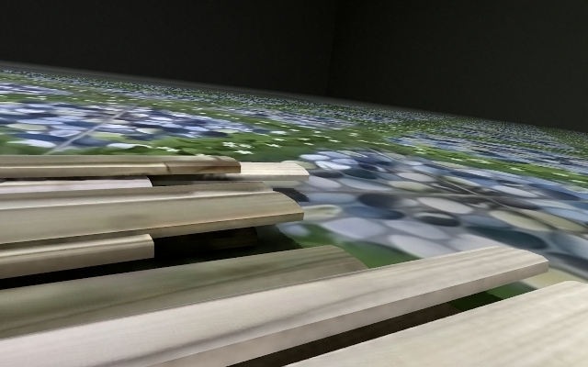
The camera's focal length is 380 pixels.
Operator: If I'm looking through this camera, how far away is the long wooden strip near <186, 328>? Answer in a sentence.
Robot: From the lens, the long wooden strip near <186, 328> is about 3.4 inches away.
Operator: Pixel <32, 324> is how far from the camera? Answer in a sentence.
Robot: From the look of it, pixel <32, 324> is 4.0 inches from the camera.
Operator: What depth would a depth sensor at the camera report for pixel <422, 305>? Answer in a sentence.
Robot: Along the camera's viewing axis, pixel <422, 305> is 4.6 inches out.
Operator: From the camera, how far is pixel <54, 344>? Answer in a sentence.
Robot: Along the camera's viewing axis, pixel <54, 344> is 3.0 inches out.
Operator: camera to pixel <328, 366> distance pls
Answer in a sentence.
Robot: The camera sees pixel <328, 366> at a depth of 3.4 inches.
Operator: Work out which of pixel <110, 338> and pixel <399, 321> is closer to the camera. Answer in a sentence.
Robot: Comparing how far pixel <110, 338> and pixel <399, 321> are from the camera, the nearer is pixel <110, 338>.
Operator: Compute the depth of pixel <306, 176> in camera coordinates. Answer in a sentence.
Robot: From where the picture was taken, pixel <306, 176> is about 11.7 inches away.
